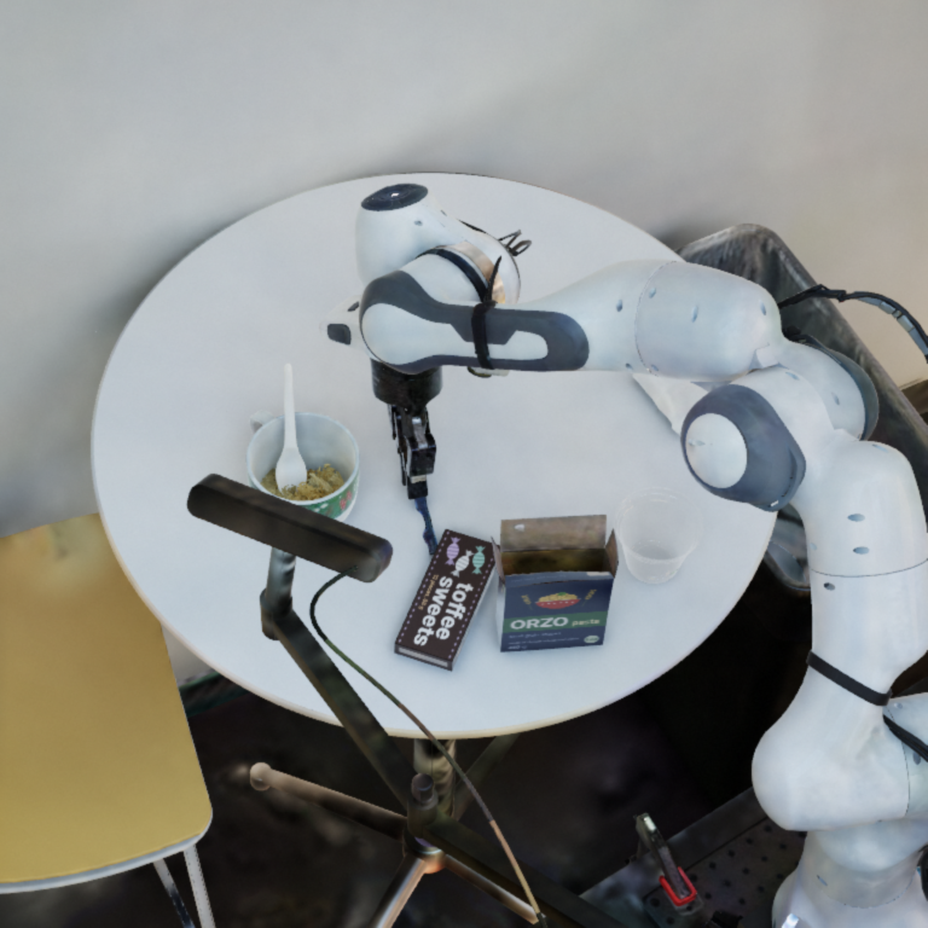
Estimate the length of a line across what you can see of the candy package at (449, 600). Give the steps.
Actual span ~ 6.7 cm
Opposite edges: (419, 587), (477, 612)
Span in the image = sqrt((477 - 419)**2 + (612 - 587)**2) = 63 px
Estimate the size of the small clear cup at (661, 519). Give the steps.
Actual span ~ 9.5 cm
Opposite edges: (627, 564), (682, 493)
Span in the image = sqrt((682 - 627)**2 + (564 - 493)**2) = 90 px
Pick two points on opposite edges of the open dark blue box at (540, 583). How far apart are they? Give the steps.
Actual span ~ 11.9 cm
Opposite edges: (498, 586), (613, 579)
Span in the image = sqrt((613 - 498)**2 + (586 - 579)**2) = 115 px
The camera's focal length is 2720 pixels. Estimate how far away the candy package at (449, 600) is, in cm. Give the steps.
Depth = focal length * actual span / span in the image = 2720 * 6.7 / 63 = 289.3 cm
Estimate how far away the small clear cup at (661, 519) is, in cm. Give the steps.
Depth = focal length * actual span / span in the image = 2720 * 9.5 / 90 = 287.1 cm
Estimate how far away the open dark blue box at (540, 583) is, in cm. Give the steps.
Depth = focal length * actual span / span in the image = 2720 * 11.9 / 115 = 281.5 cm
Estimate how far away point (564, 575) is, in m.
2.722
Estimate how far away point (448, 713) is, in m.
2.788
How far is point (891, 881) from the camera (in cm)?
260.4
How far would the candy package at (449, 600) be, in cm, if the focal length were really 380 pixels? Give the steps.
Depth = focal length * actual span / span in the image = 380 * 6.7 / 63 = 40.4 cm
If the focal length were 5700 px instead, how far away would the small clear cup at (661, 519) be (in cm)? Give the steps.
Depth = focal length * actual span / span in the image = 5700 * 9.5 / 90 = 601.7 cm
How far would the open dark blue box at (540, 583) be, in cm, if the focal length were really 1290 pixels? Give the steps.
Depth = focal length * actual span / span in the image = 1290 * 11.9 / 115 = 133.5 cm
